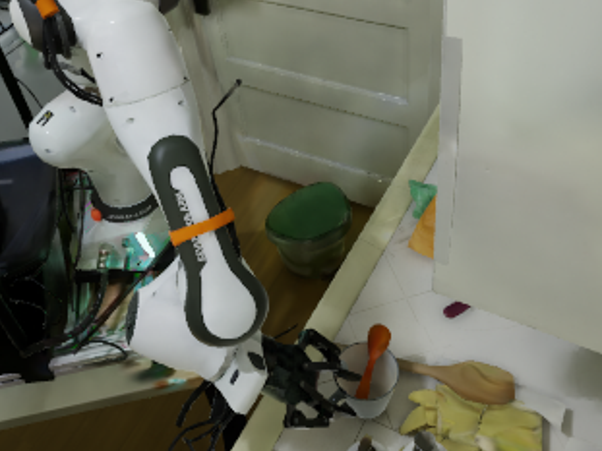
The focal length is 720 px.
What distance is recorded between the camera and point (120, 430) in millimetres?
2195

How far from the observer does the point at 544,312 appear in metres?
0.82

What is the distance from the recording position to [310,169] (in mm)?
2639

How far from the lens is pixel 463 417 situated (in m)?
1.12

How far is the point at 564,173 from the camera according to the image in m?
0.66

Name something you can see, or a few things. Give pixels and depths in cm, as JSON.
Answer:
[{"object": "green bin", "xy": [312, 223], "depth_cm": 232.6}, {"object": "yellow rubber gloves", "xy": [506, 428], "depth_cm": 110.6}]

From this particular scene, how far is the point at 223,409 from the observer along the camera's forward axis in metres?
1.03

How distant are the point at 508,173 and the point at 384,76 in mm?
1503

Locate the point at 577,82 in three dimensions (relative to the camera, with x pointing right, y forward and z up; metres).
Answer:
(0.221, 0.584, 0.115)

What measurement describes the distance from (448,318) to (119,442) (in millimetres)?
1291

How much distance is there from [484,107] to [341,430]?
678 mm

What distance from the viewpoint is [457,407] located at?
1138mm

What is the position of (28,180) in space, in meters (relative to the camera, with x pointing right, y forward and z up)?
(-0.513, 1.320, 0.083)

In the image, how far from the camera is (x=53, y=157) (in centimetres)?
110.7

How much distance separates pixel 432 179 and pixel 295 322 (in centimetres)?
102.4
